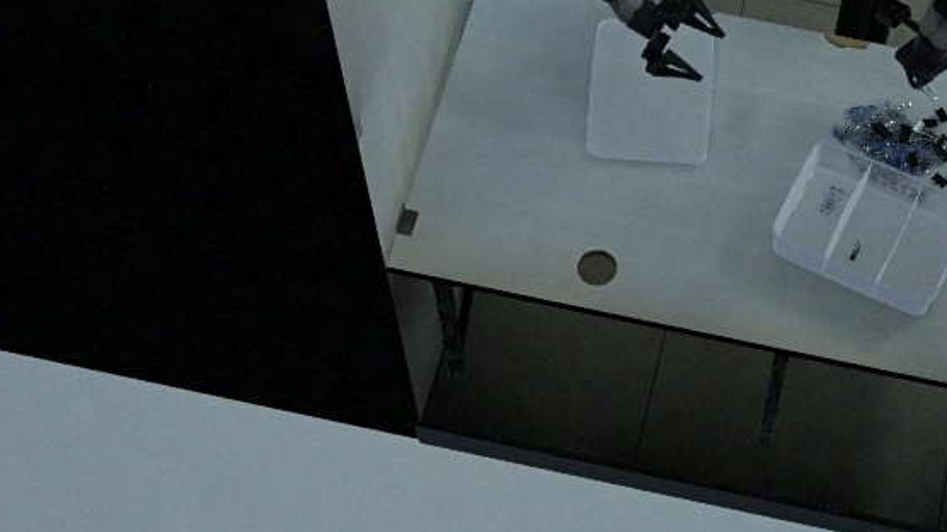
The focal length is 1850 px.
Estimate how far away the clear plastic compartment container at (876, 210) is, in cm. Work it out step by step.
Physical size ≈ 21.4 cm
Opposite edges: (844, 286), (896, 168)
Size in pixels = sqrt((896 - 844)^2 + (286 - 168)^2) = 129 px
Depth = focal length * physical size / size in pixels = 1850 * 21.4 / 129 = 306.9 cm
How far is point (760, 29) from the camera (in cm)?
321.8
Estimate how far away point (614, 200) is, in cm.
303.0
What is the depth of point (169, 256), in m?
3.758
